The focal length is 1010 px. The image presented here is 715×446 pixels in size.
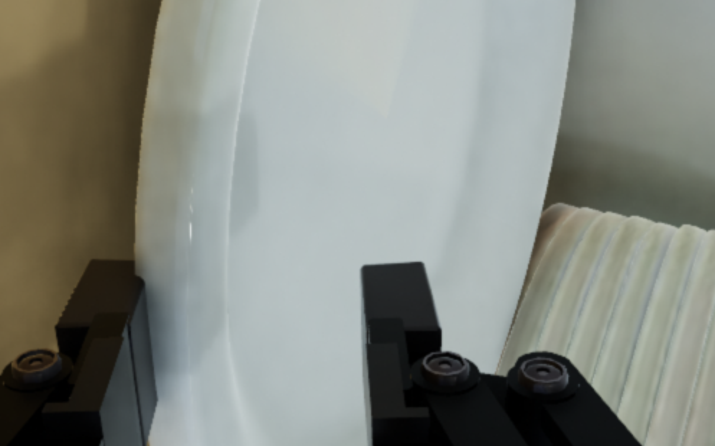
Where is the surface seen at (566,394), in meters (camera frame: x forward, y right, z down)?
(0.101, 0.021, 0.017)

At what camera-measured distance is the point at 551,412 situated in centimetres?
9.9

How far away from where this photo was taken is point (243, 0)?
0.120m

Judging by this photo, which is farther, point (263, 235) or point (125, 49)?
point (263, 235)

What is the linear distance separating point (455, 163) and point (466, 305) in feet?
0.129

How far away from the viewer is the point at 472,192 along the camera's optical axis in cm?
27.7

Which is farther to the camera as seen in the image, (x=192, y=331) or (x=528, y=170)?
(x=528, y=170)

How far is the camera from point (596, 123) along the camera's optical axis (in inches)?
13.81

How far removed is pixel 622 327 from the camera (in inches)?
11.21

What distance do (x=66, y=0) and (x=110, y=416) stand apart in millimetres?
55

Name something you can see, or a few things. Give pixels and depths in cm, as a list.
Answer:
- white plate [596, 298]: 29.3 cm

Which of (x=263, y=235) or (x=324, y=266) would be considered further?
(x=324, y=266)

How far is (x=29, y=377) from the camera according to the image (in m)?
0.100

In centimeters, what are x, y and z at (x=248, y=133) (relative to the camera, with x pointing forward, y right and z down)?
(15.9, -1.7, -1.4)

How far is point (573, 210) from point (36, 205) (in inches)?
9.80

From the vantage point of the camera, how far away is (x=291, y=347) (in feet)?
0.624

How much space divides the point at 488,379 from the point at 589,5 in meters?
0.221

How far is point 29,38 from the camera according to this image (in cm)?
12.2
